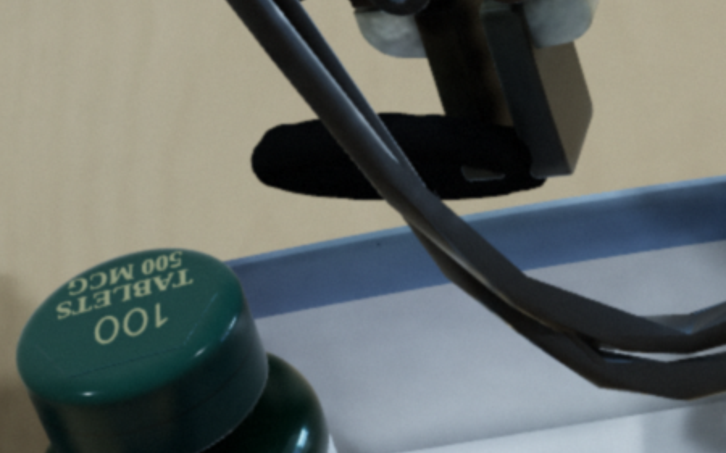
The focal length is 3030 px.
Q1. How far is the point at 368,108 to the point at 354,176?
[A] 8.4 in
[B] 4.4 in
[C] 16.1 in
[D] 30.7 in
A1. A

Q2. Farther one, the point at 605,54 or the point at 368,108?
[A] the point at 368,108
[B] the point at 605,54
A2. B

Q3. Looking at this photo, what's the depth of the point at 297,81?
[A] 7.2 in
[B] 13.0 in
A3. B

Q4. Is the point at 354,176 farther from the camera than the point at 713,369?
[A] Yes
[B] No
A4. A

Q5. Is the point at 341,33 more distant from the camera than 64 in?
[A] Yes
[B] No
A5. B

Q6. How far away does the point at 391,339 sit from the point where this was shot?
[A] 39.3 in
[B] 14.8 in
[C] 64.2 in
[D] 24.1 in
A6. D

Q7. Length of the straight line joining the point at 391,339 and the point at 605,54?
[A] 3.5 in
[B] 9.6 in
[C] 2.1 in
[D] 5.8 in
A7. D

